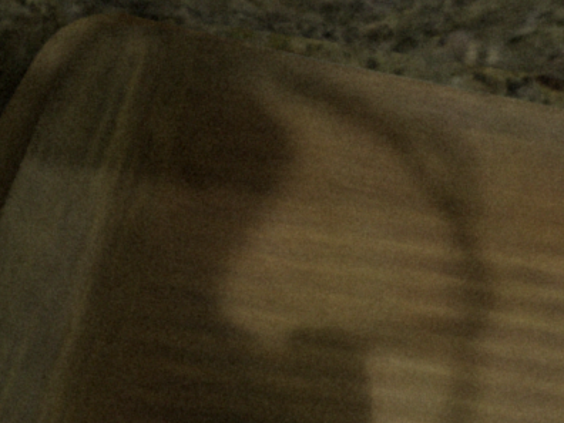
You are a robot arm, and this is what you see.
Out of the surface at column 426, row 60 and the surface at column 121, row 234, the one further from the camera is the surface at column 426, row 60.
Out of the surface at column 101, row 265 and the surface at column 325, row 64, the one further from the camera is the surface at column 325, row 64.
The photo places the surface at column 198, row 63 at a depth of 13.8 cm.
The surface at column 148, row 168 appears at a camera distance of 12.8 cm.
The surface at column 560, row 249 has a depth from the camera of 12.7 cm.
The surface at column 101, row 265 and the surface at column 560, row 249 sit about 15.8 cm from each other.
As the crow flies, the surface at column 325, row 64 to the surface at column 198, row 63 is 4.6 cm.
